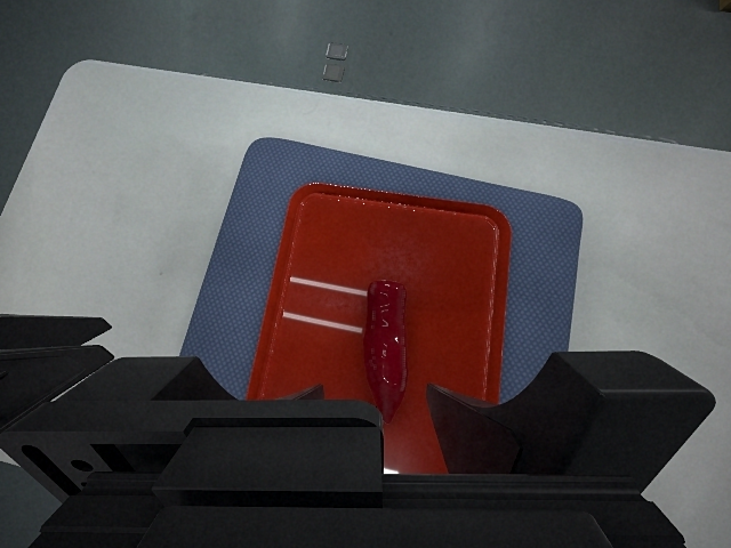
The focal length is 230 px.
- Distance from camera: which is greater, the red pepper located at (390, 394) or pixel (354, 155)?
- Pixel (354, 155)
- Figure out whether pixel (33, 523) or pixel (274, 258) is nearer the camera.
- Pixel (274, 258)
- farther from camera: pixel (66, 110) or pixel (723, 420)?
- Pixel (66, 110)
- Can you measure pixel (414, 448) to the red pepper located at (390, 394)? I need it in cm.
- Approx. 7.8 centimeters
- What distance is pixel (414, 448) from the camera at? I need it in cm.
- Approx. 21.6 centimeters
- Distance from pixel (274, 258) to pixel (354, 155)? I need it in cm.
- Approx. 17.0 centimeters
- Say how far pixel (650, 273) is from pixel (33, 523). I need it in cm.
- Approx. 217.4 centimeters
